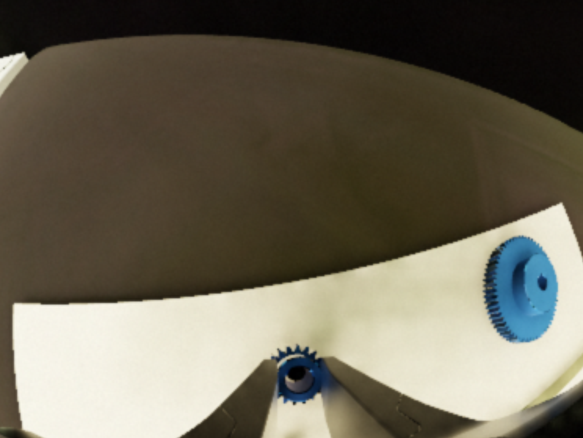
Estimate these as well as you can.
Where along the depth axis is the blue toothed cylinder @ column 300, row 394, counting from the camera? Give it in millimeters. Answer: 80 mm
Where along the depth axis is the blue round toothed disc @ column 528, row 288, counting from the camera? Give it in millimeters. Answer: 114 mm
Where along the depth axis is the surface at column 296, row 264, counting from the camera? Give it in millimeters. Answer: 141 mm
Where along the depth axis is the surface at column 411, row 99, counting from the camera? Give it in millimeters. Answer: 194 mm
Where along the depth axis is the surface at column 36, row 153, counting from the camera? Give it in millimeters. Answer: 153 mm
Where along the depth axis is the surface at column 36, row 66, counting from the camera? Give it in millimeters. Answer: 194 mm
